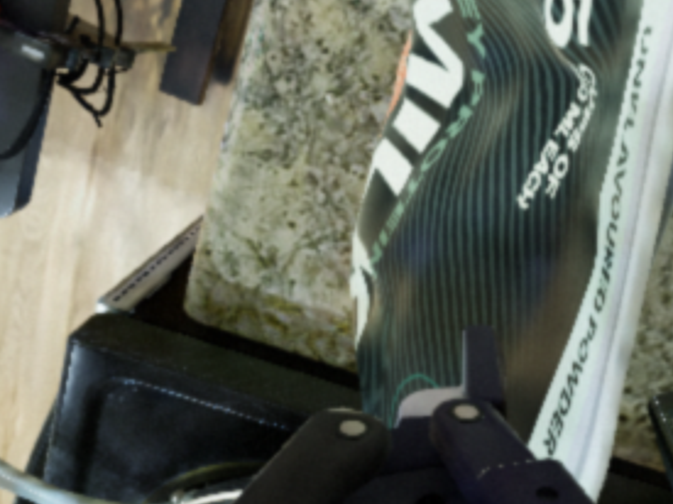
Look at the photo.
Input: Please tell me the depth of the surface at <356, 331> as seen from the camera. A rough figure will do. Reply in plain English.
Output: Relative to the camera, the surface at <356, 331> sits at a depth of 35 cm.
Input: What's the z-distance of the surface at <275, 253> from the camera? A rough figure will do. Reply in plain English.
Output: The picture puts the surface at <275, 253> at a depth of 51 cm.
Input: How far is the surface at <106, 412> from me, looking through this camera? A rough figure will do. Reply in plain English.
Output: From the viewpoint of this photo, the surface at <106, 412> is 52 cm away.
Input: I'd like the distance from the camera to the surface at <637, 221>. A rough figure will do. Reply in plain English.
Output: The surface at <637, 221> has a depth from the camera of 14 cm.
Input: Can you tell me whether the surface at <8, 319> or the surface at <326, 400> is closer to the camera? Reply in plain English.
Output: Out of the surface at <8, 319> and the surface at <326, 400>, closest to the camera is the surface at <326, 400>.
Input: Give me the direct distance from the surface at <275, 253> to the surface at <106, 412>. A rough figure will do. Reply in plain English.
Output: The estimated distance from the surface at <106, 412> to the surface at <275, 253> is 16 cm.
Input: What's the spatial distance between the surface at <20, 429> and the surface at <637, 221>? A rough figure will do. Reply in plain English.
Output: A straight line from the surface at <20, 429> to the surface at <637, 221> would be 187 cm long.
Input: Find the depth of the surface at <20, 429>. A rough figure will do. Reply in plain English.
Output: The estimated depth of the surface at <20, 429> from the camera is 179 cm.
